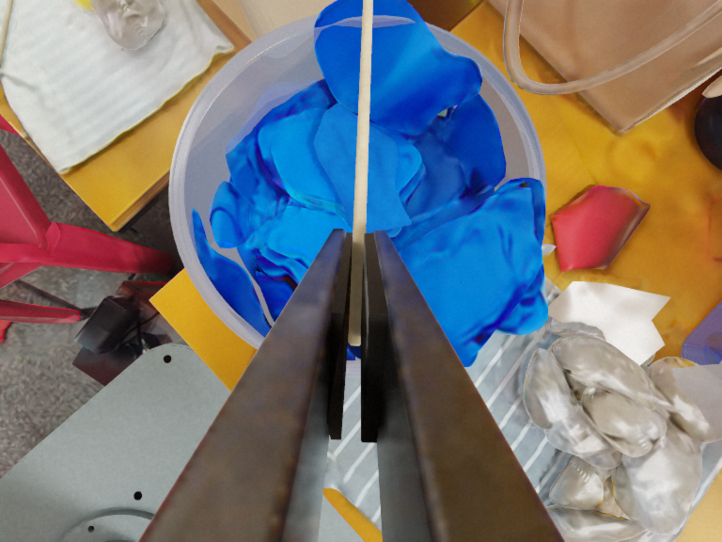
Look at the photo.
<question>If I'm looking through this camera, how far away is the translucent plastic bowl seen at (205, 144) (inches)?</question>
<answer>That's 7.1 inches.</answer>
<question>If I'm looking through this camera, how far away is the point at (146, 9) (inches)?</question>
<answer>It's roughly 12.1 inches from the lens.</answer>
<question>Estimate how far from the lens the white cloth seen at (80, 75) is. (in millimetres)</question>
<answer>Looks like 325 millimetres.</answer>
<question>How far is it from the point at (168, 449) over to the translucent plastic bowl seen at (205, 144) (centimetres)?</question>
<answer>~45.9 centimetres</answer>
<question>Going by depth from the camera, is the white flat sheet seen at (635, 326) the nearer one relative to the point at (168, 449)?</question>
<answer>Yes.</answer>
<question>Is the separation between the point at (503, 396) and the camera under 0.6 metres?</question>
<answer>Yes.</answer>
